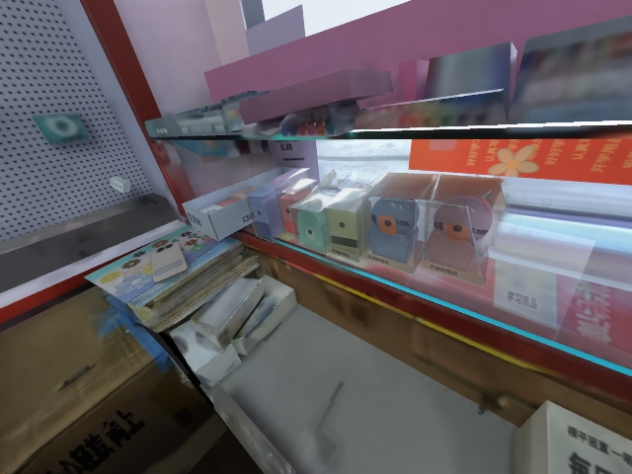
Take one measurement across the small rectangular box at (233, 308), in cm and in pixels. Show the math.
Actual size ~ 10.1 cm
Edge pixels: (215, 294), (246, 318)
Size in pixels = sqrt((246 - 215)**2 + (318 - 294)**2) = 39 px
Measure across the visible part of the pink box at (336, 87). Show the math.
Actual size ~ 19.1 cm
Edge pixels: (239, 109), (390, 76)
Size in pixels = sqrt((390 - 239)**2 + (109 - 76)**2) = 155 px
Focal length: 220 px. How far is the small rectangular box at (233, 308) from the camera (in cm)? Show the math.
Depth = focal length * actual size / size in pixels = 220 * 10.1 / 39 = 57.0 cm
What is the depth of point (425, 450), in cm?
36.7
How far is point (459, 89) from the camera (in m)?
0.23
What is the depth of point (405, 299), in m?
0.31
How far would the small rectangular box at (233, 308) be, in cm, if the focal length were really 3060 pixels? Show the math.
Depth = focal length * actual size / size in pixels = 3060 * 10.1 / 39 = 792.5 cm
